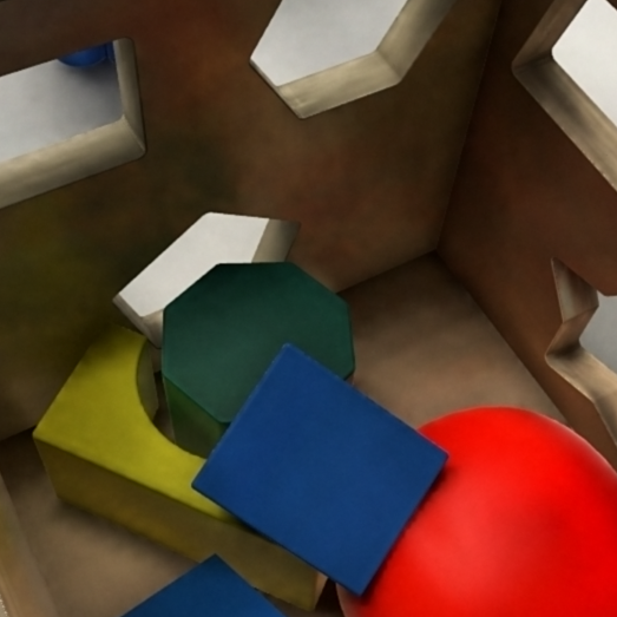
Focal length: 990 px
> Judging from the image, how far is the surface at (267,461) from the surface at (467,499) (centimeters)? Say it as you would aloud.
four centimetres
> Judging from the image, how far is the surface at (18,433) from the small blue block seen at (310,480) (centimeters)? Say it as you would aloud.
nine centimetres
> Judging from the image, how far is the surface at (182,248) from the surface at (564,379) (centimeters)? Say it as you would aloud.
eleven centimetres
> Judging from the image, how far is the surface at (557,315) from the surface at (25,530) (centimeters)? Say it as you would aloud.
twelve centimetres
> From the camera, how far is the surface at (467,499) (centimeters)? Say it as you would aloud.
seventeen centimetres
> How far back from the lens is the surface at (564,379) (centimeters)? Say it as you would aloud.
twenty-two centimetres
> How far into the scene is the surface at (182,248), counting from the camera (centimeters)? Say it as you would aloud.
twenty-seven centimetres
